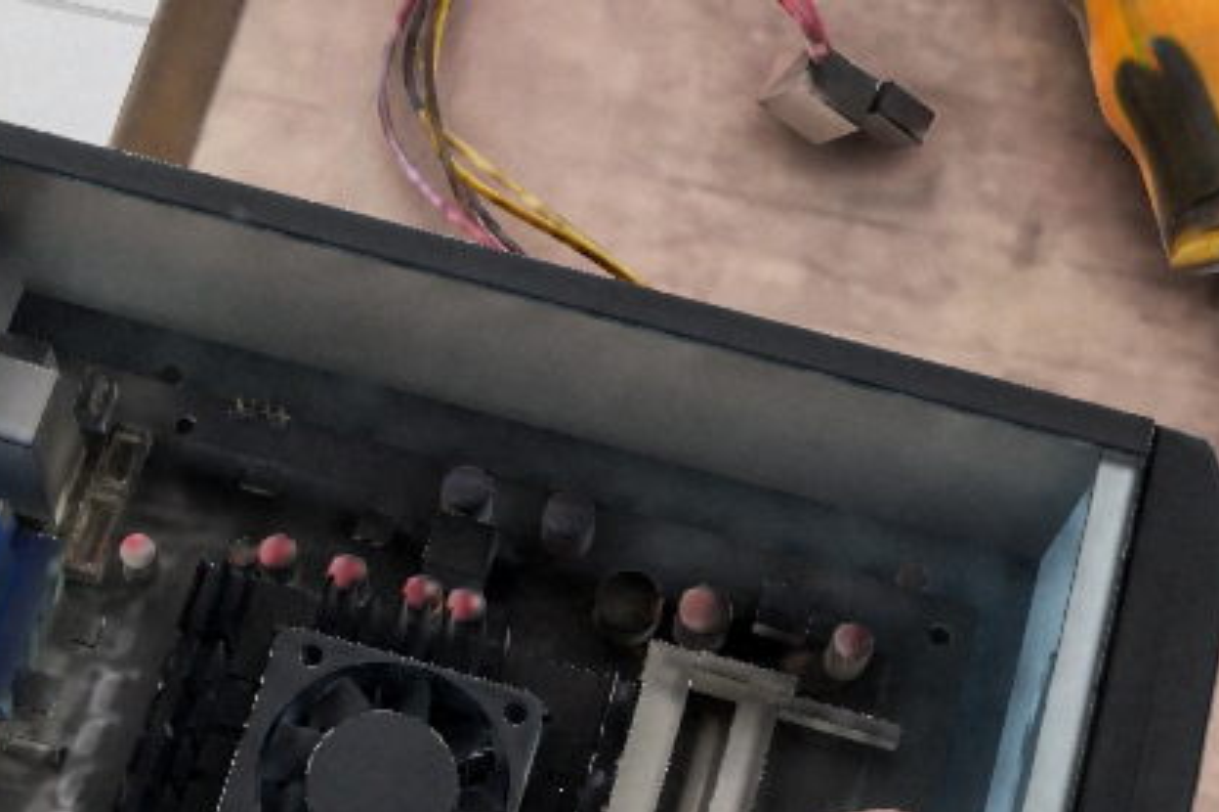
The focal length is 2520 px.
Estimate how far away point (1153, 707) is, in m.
0.353
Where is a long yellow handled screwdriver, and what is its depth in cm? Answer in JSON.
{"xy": [1208, 206], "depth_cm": 42.8}
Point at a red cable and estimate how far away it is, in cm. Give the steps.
Pixel: (804, 83)
Endpoints: (797, 130), (857, 64)
Apparent span = sqrt((857 - 797)^2 + (130 - 64)^2) = 89 px
Actual span ≈ 1.6 cm
Distance from the camera = focal length * actual span / apparent span = 2520 * 1.6 / 89 = 45.3 cm
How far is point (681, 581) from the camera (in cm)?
41.9
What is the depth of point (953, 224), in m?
0.453
